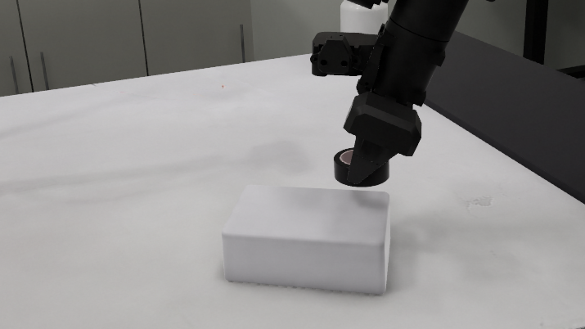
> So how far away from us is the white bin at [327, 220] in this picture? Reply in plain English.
67 centimeters.
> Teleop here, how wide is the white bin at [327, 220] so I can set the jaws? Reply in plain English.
16 centimeters
